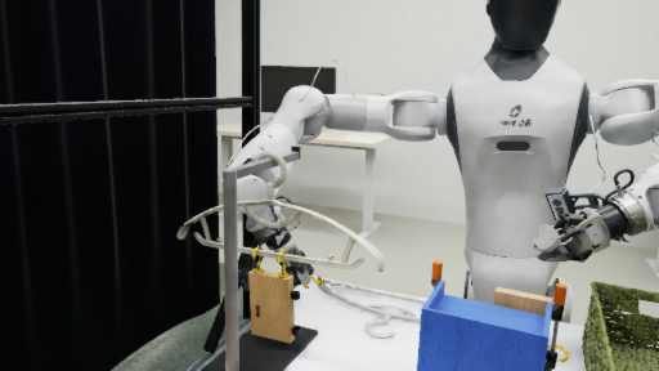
The spot at (31, 81) sits 1.52 m from the camera.
The wooden panel at (277, 304) sits 0.92 m from the camera.
The metal stand at (250, 349) sits 0.93 m from the camera.
The spot at (313, 117) sits 1.22 m from the camera.
The spot at (102, 151) sits 1.76 m from the camera.
The spot at (196, 70) sits 2.23 m from the camera.
